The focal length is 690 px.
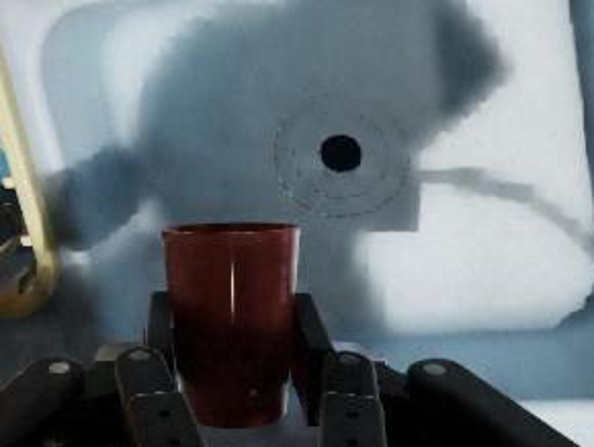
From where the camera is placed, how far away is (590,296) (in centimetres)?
29.8

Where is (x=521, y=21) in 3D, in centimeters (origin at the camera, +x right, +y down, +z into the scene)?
(8.2, -7.6, 26.9)

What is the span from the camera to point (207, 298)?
185 millimetres

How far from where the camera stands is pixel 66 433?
0.496 feet

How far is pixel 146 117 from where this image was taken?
1.003 feet

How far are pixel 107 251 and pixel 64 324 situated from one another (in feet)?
0.116

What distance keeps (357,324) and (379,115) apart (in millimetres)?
94

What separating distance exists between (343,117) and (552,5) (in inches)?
3.43

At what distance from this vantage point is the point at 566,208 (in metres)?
0.290

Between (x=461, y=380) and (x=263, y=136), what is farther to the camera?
(x=263, y=136)

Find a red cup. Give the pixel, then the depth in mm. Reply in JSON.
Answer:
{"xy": [240, 296], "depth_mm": 185}

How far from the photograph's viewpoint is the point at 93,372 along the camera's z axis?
16.3 centimetres

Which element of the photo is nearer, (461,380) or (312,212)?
(461,380)

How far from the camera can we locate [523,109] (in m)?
0.280

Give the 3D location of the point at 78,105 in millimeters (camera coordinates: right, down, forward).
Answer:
(-91, -49, 273)

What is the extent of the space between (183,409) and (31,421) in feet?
0.104

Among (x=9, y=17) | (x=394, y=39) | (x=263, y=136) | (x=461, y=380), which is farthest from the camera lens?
(x=263, y=136)

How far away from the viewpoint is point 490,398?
158 mm
